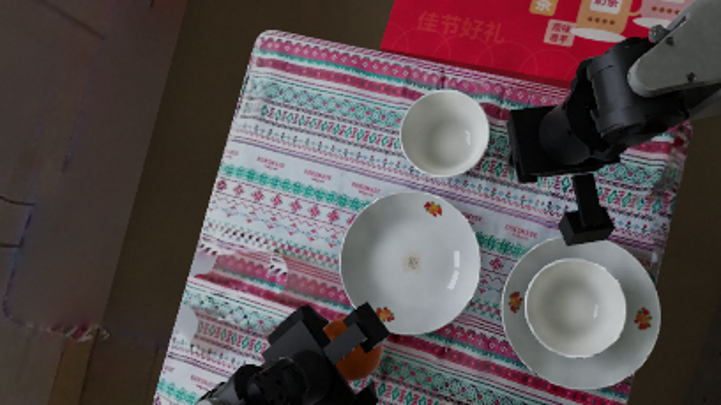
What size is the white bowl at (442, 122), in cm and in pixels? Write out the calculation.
Physical size ≈ 11.1 cm
Edge pixels: (399, 134), (489, 134)
Apparent size = 489 − 399 = 90 px
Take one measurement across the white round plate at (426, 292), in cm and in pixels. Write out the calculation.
Physical size ≈ 17.7 cm
Edge pixels: (353, 221), (469, 302)
Apparent size = √((469 − 353)² + (302 − 221)²) = 141 px
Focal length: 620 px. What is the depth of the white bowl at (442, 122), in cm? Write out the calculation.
Distance from the camera = focal length × physical size / apparent size = 620 × 11.1 / 90 = 76.5 cm
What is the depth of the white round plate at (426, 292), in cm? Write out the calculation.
Distance from the camera = focal length × physical size / apparent size = 620 × 17.7 / 141 = 77.8 cm
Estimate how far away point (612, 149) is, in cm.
49.3
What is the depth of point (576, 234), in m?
0.566
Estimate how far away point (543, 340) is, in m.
0.690
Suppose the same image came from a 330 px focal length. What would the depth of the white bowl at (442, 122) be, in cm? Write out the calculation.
Distance from the camera = focal length × physical size / apparent size = 330 × 11.1 / 90 = 40.7 cm
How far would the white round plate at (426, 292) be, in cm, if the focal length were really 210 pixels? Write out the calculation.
Distance from the camera = focal length × physical size / apparent size = 210 × 17.7 / 141 = 26.4 cm
